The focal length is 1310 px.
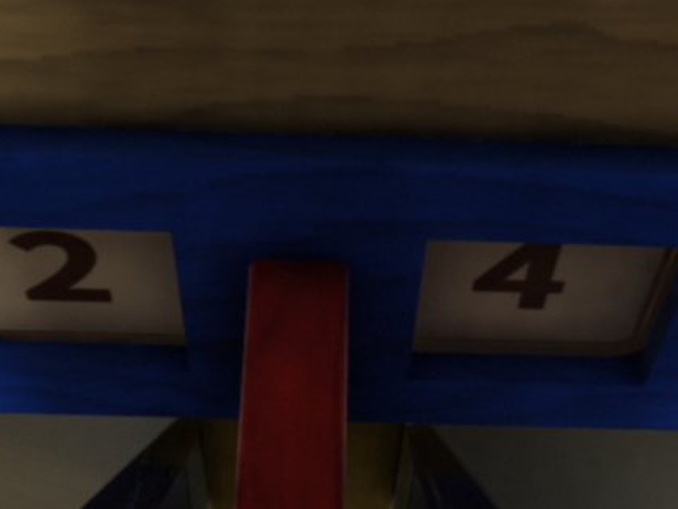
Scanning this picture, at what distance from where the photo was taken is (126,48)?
9.1 centimetres

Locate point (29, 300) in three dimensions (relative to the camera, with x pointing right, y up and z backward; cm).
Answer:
(-2.8, -0.4, -11.9)

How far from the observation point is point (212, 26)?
89 millimetres

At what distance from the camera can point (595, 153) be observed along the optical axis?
9.7 cm

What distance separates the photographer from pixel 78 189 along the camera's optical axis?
0.323 feet

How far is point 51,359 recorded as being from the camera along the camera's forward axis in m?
0.12

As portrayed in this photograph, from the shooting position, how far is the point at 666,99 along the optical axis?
3.70 inches

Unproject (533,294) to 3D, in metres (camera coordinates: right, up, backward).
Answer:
(0.017, -0.004, -0.117)

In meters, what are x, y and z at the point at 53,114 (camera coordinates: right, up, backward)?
(-0.021, 0.010, -0.096)

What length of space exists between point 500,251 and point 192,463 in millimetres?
42

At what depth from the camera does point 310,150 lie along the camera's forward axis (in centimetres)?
9.6

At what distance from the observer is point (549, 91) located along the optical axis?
0.09 meters

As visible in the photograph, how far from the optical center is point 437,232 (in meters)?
0.10

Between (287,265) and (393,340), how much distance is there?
0.050 ft
